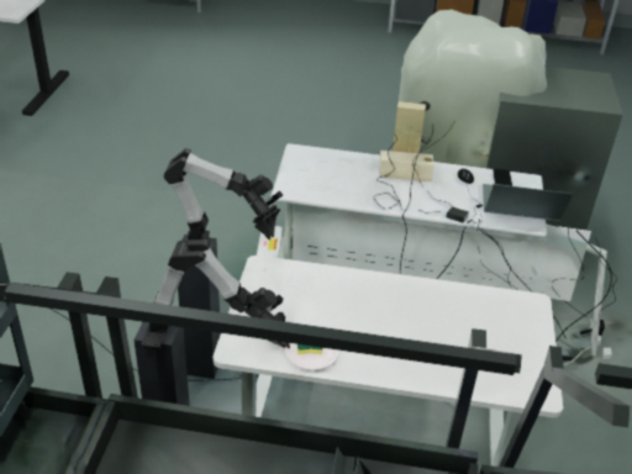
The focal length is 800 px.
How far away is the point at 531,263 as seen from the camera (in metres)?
3.670

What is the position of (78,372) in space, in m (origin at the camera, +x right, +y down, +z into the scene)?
(-1.104, 0.628, 3.708)

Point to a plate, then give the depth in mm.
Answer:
(307, 363), 2782 mm

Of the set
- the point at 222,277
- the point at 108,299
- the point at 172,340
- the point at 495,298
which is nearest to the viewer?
the point at 108,299

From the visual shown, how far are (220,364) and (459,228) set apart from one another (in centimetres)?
138.2

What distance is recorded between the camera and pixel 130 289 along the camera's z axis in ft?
13.690

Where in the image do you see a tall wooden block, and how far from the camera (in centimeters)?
[407,141], 372.0 centimeters

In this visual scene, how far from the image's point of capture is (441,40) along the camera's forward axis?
392.3 centimetres

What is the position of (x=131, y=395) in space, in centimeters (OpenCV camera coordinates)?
(-60.5, 52.0, 261.8)

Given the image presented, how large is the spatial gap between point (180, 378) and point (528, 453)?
154.0cm

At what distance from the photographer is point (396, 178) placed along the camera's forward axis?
12.137ft

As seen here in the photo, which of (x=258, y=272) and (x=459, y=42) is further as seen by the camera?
(x=459, y=42)

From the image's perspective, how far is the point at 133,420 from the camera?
2.649 m

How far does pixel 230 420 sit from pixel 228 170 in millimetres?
998

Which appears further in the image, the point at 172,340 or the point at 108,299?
the point at 172,340

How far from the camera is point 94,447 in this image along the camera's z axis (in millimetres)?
2458

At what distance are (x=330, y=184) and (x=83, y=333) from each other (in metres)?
1.510

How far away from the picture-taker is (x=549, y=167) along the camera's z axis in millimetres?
4034

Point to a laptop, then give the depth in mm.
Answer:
(544,201), 3374 mm

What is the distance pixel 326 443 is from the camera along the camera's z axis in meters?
2.561
